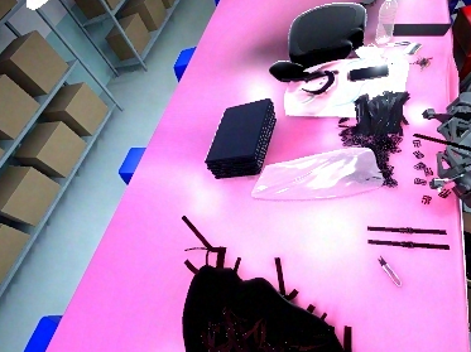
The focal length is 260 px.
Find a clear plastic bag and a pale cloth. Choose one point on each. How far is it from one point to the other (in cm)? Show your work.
Clear plastic bag: pixel (298, 173), depth ≈ 109.7 cm
Pale cloth: pixel (326, 106), depth ≈ 124.1 cm
Gap in the image plane ≈ 38.8 cm
Depth gap = 124.1 − 109.7 = 14.4 cm
Total distance = √(gap in the image plane² + depth gap²) = √(38.8² + 14.4²) = 41.4 cm
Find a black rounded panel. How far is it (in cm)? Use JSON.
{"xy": [306, 39], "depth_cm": 145.4}
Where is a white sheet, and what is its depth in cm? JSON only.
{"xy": [400, 77], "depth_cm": 116.7}
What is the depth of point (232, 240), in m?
1.11
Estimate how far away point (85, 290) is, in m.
1.31
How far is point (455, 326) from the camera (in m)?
0.71
